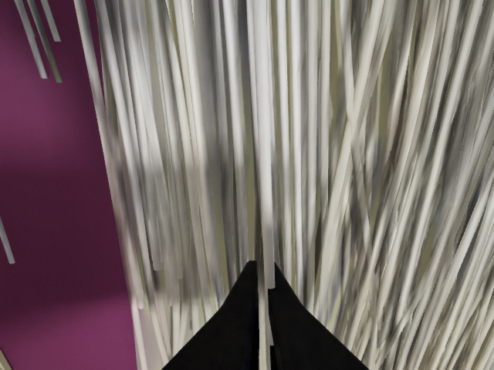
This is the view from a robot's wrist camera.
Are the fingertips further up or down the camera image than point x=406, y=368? up
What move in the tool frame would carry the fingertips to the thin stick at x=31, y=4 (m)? left by 0.068 metres, then up by 0.085 metres, then forward by 0.018 metres
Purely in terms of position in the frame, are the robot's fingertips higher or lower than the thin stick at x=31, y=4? lower
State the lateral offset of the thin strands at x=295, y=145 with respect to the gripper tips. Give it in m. right by 0.011 metres
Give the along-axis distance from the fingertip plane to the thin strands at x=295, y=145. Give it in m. 0.015 metres
